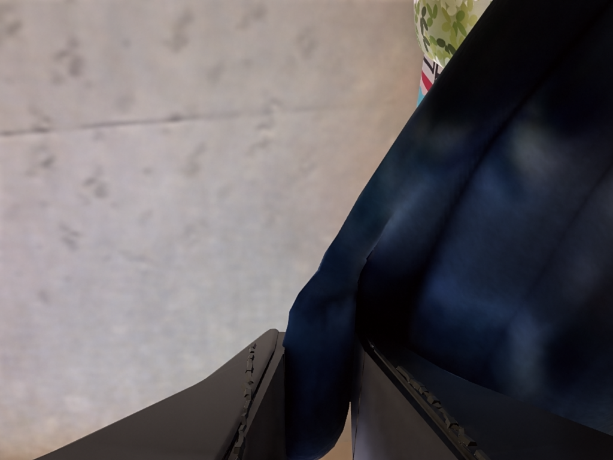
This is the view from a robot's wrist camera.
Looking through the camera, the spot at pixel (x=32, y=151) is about 1.42 m away.
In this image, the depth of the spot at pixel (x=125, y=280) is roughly 1.66 m.
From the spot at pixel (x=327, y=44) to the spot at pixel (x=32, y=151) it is 0.64 m.
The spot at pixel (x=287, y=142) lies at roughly 1.52 m from the camera.
